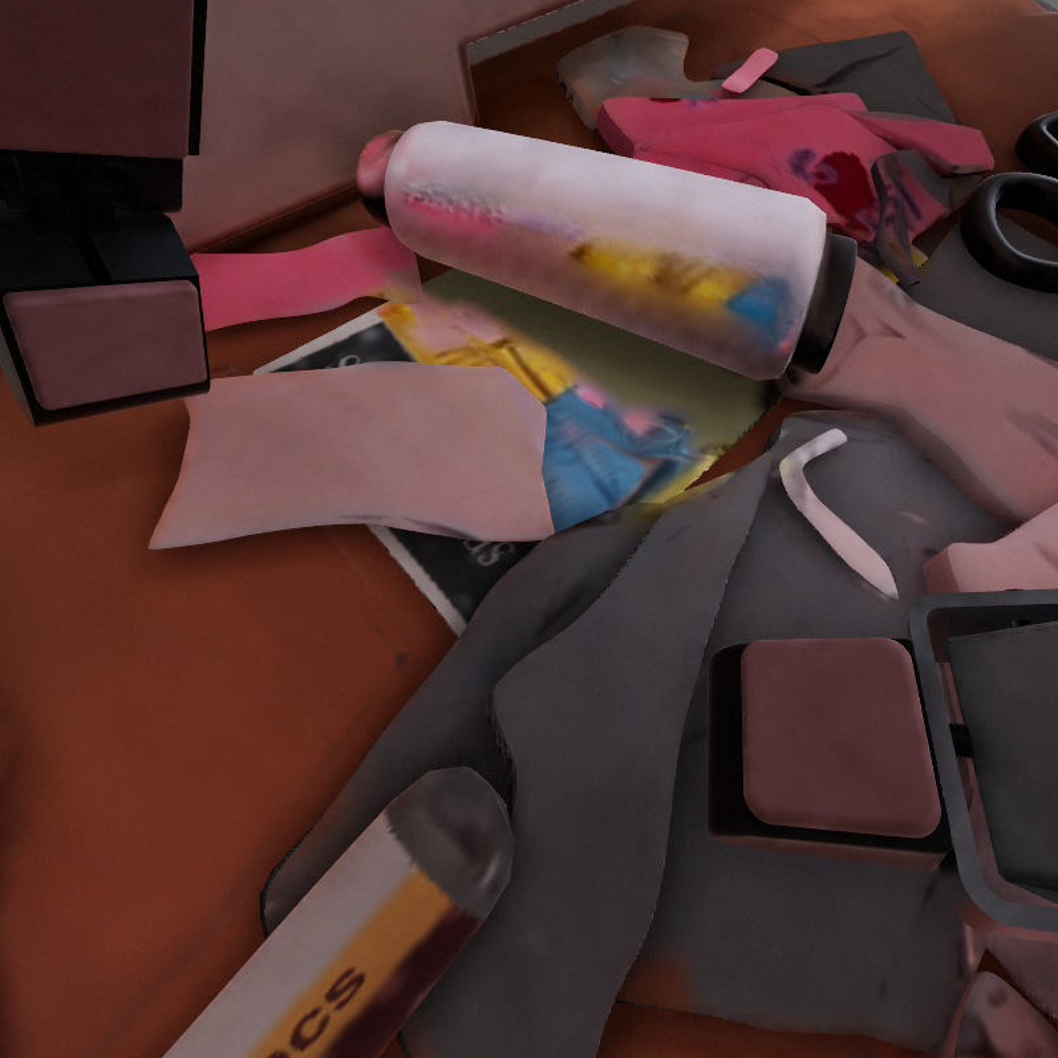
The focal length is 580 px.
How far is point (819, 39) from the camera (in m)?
0.224
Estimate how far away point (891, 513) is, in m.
0.131
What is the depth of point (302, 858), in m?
0.104
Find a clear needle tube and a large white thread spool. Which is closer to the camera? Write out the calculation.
Clear needle tube: at (402, 916), depth ≈ 8.5 cm
Large white thread spool: at (694, 240), depth ≈ 12.0 cm
Compare the depths: 8.5 < 12.0
Answer: clear needle tube
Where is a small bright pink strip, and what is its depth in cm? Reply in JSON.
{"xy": [303, 270], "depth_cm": 16.0}
